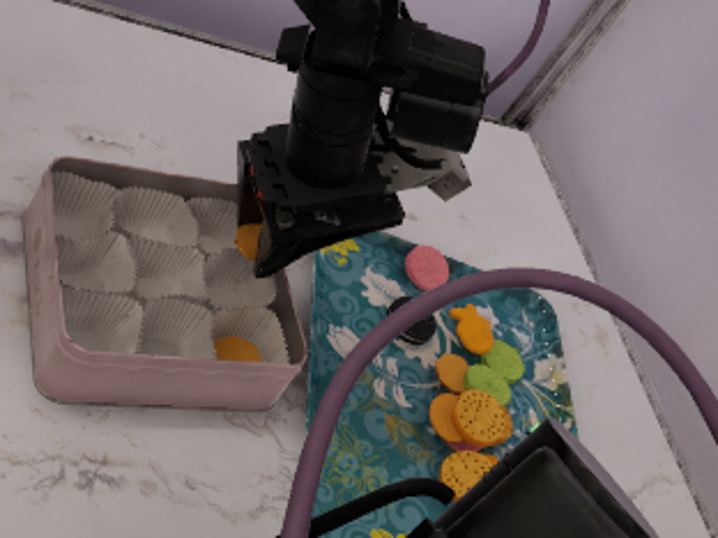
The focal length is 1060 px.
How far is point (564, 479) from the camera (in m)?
0.33
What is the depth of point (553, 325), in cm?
105.4
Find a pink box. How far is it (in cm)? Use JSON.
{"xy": [159, 389], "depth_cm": 74.4}
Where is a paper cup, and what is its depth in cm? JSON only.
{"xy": [153, 217], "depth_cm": 86.8}
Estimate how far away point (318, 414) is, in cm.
30.4
